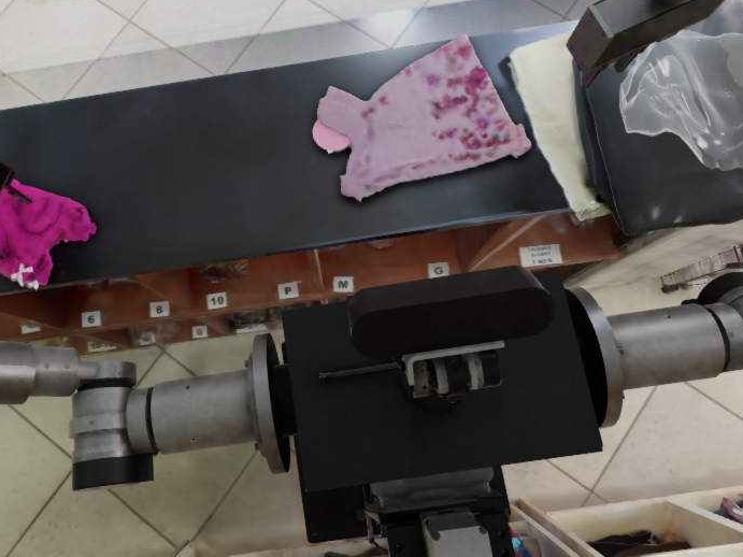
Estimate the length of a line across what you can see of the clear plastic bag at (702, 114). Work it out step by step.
True size ~ 18.9 cm
Edge pixels: (702, 163), (703, 34)
Apparent size = sqrt((703 - 702)**2 + (163 - 34)**2) = 129 px
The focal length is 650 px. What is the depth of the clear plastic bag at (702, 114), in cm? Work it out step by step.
Depth = focal length * true size / apparent size = 650 * 18.9 / 129 = 95.2 cm
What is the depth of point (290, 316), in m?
0.669
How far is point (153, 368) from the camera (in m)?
2.055
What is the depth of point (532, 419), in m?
0.624
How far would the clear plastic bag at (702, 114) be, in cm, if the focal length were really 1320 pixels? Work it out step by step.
Depth = focal length * true size / apparent size = 1320 * 18.9 / 129 = 193.4 cm
